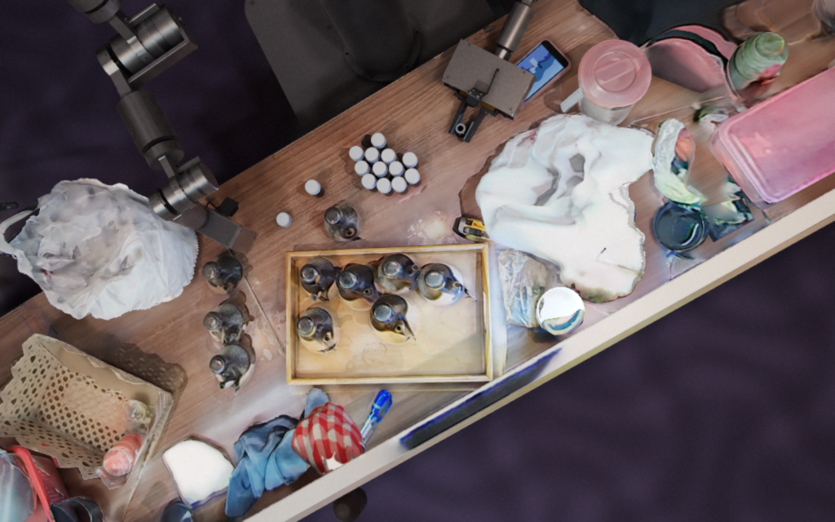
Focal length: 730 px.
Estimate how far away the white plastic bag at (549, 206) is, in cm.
131.0
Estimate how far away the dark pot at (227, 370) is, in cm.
137.3
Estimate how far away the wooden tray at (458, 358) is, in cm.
136.7
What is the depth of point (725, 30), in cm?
128.9
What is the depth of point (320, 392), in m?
1.353
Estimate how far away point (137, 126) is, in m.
1.119
